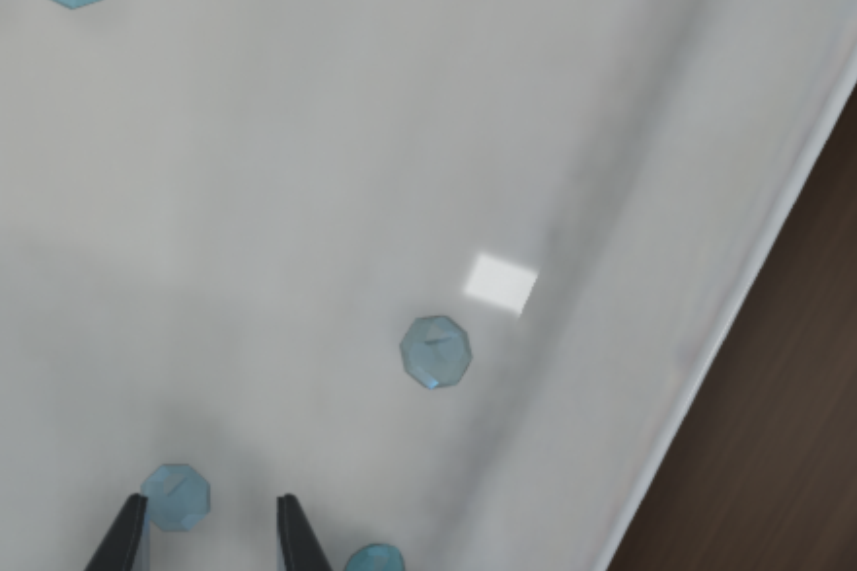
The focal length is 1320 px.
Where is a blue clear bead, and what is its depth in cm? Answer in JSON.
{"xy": [170, 497], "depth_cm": 19.8}
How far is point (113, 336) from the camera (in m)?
0.20
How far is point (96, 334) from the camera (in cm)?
19.7
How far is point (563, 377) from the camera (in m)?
0.19
